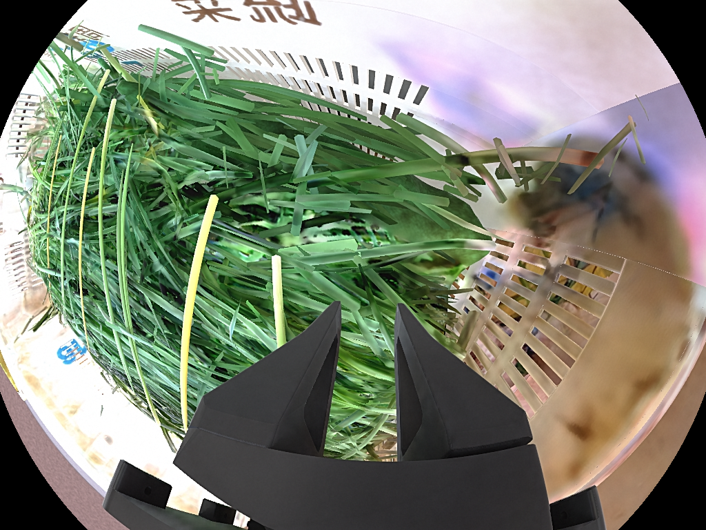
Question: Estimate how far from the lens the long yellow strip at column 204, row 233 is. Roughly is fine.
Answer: Close to 14 cm.

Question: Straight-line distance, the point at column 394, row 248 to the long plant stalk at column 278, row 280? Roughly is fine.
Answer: They're about 8 cm apart.

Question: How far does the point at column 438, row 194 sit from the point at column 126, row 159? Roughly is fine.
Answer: Best guess: 31 cm.

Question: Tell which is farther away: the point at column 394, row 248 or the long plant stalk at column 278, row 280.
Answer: The point at column 394, row 248, it's more distant.

